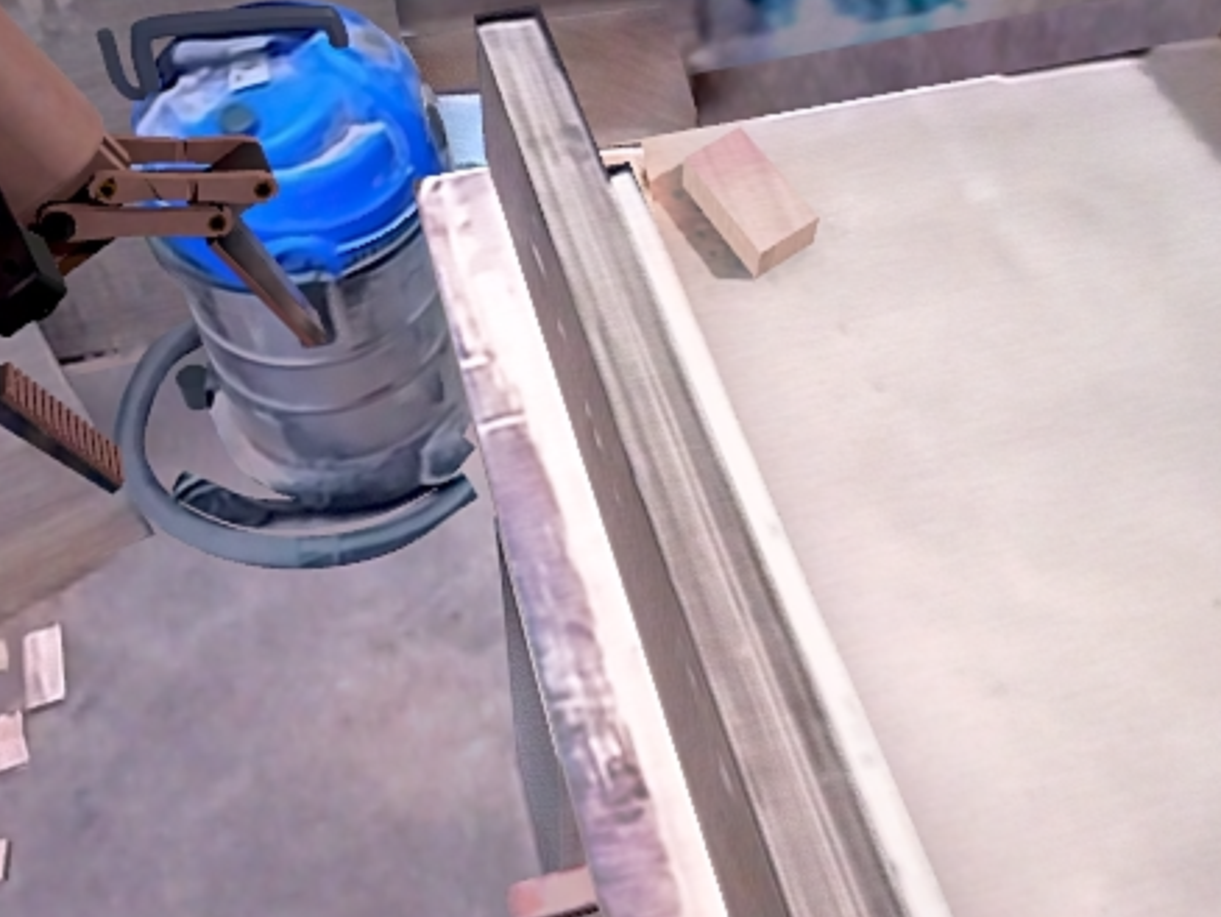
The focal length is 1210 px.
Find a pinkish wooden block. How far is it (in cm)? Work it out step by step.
Location: (723, 179)
Edges: (716, 225), (780, 175)
Apparent size = sqrt((780 - 716)**2 + (225 - 175)**2) = 81 px
Actual size ~ 4.9 cm
Distance = focal length * actual size / apparent size = 1210 * 4.9 / 81 = 73.2 cm
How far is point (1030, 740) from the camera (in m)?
0.533
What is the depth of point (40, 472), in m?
1.502
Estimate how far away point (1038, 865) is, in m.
0.500
